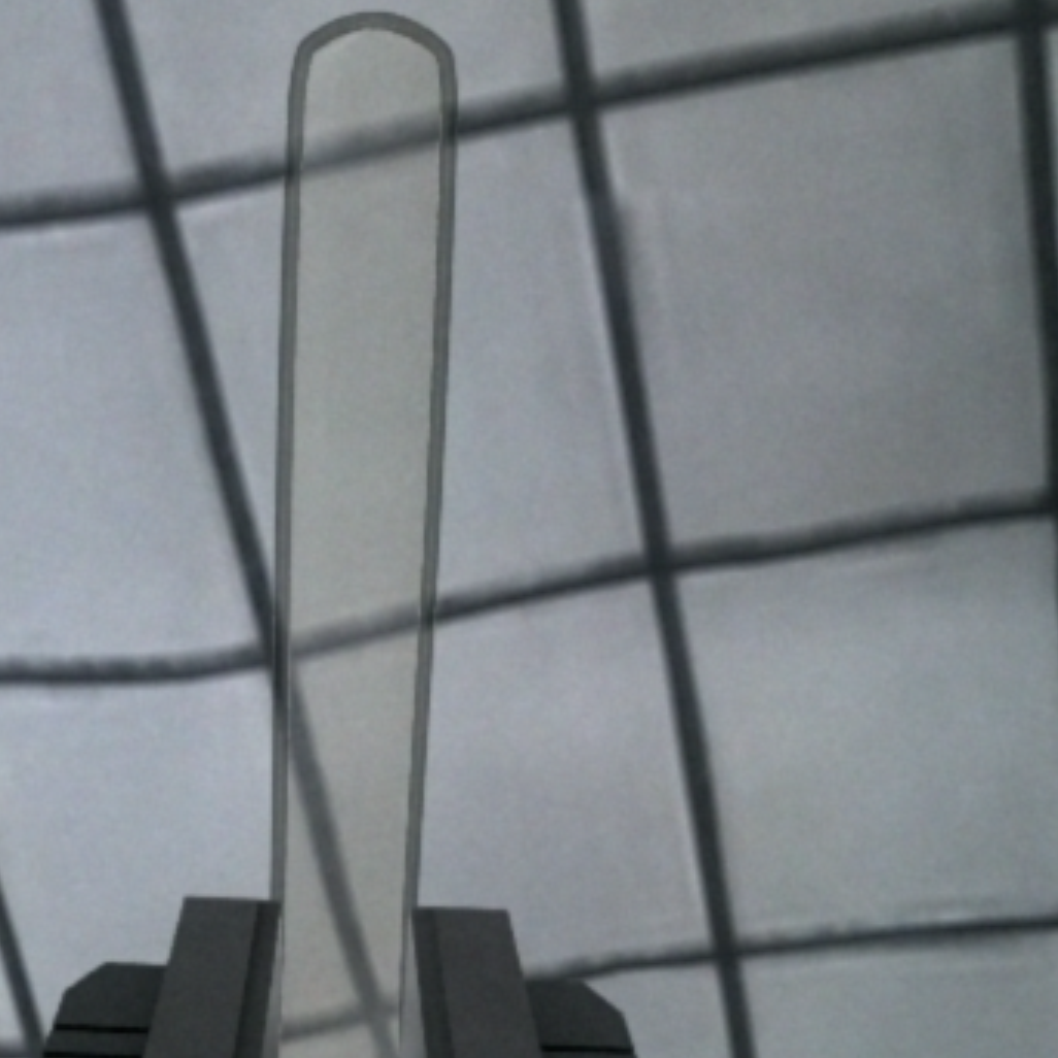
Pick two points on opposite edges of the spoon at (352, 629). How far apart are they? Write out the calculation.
Actual size ≈ 1.0 cm
Edges: (272, 627), (435, 633)
Size in pixels = sqrt((435 - 272)^2 + (633 - 627)^2) = 163 px
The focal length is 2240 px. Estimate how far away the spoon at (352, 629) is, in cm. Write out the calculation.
Depth = focal length * actual size / size in pixels = 2240 * 1.0 / 163 = 13.7 cm
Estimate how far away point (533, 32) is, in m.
0.19
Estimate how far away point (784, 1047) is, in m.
0.24
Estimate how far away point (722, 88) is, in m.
0.19
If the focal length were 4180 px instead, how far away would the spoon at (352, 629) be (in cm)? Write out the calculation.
Depth = focal length * actual size / size in pixels = 4180 * 1.0 / 163 = 25.6 cm
